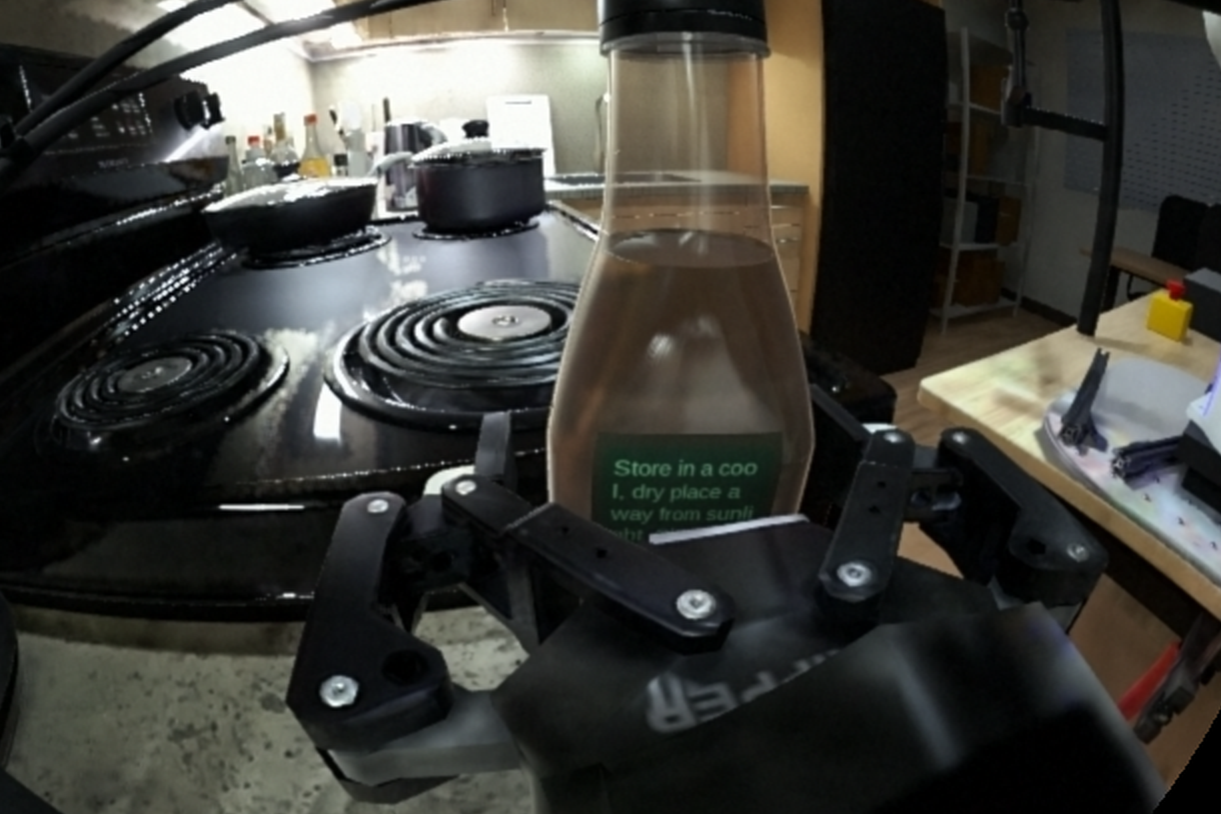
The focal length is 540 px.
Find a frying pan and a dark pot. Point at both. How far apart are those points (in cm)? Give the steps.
Frying pan: pixel (310, 227), depth ~ 61.9 cm
Dark pot: pixel (522, 197), depth ~ 67.9 cm
Gap across the image ~ 26.5 cm
Depth gap = 67.9 - 61.9 = 6.0 cm
Total distance = sqrt(gap across the image**2 + depth gap**2) = sqrt(26.5**2 + 6.0**2) = 27.2 cm
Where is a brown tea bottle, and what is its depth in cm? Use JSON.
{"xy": [654, 341], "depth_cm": 10.7}
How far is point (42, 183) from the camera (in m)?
0.309
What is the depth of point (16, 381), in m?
0.271
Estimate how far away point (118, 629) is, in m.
0.169
